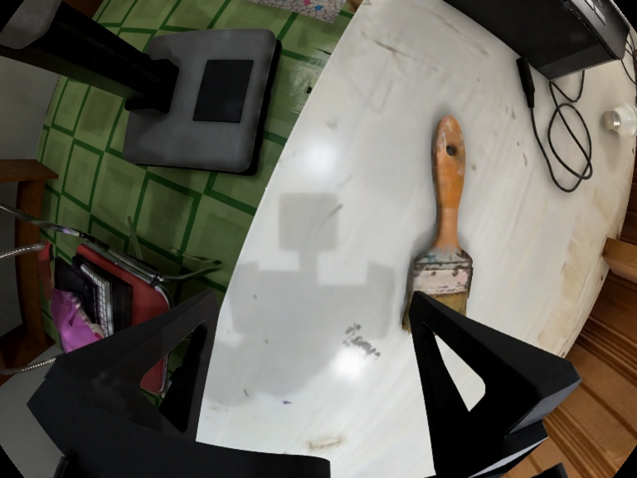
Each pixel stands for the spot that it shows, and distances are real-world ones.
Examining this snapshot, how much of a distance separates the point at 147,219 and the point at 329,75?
1.007 meters

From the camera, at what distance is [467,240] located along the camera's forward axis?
0.221m

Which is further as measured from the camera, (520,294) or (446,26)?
(520,294)

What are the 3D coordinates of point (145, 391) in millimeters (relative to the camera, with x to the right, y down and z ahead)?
(-1000, 880, 1097)

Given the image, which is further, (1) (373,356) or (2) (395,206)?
(1) (373,356)

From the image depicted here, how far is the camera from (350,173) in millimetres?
208

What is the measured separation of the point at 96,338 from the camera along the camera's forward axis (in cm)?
44.4

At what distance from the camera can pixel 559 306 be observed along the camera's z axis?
0.241m

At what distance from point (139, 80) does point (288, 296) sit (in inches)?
25.46

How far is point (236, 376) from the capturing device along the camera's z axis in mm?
248

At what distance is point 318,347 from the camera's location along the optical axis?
9.46 inches

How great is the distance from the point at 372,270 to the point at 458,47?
237mm

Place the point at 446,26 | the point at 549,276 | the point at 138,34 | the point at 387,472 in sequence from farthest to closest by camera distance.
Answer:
the point at 138,34, the point at 387,472, the point at 549,276, the point at 446,26

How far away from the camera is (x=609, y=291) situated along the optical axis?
0.773 feet

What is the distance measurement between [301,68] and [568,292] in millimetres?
979

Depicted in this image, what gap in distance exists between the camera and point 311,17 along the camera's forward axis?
754 mm

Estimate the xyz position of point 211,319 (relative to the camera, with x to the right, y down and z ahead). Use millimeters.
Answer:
(-47, 36, 105)
